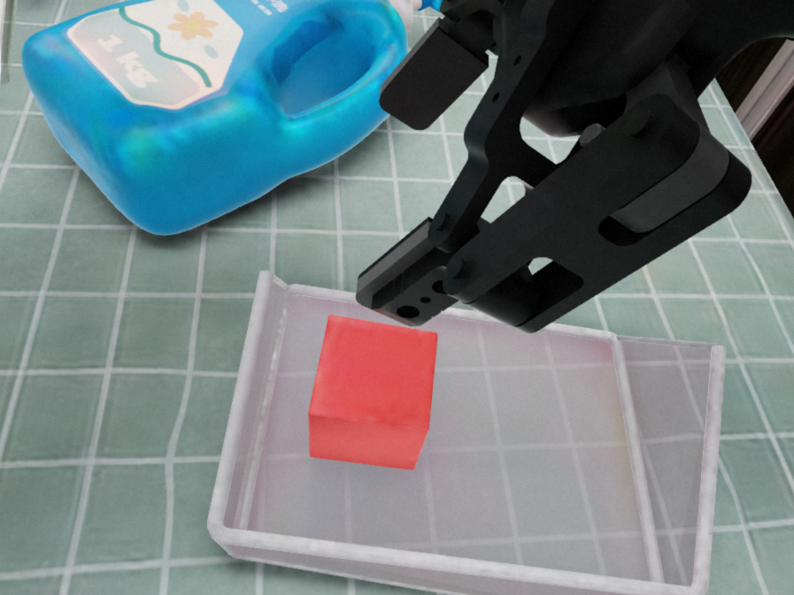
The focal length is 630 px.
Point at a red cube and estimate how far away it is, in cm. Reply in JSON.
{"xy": [364, 385], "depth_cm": 26.4}
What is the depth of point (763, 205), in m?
0.442
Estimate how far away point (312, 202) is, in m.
0.385
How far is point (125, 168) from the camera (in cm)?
30.3
